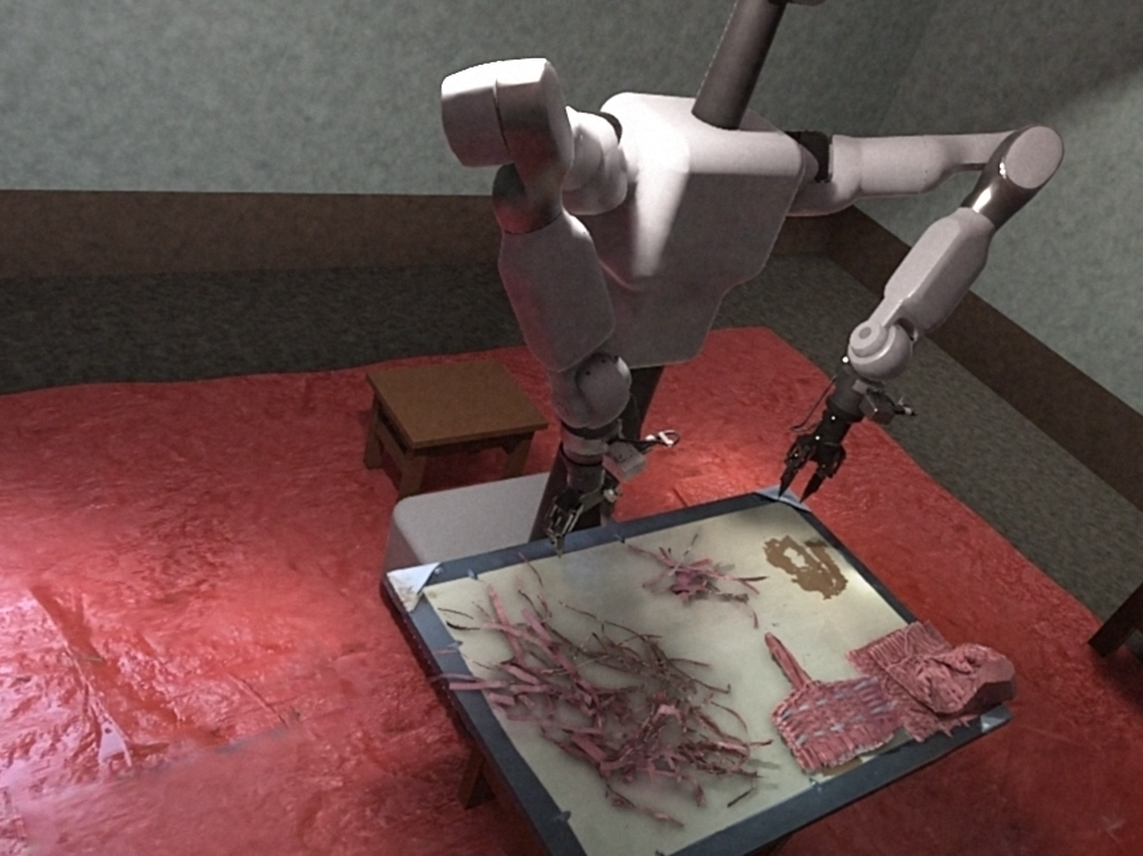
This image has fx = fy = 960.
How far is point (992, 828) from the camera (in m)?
2.133
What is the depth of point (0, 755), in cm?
162.0
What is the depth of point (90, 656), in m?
1.804
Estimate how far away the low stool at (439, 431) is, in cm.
238.2
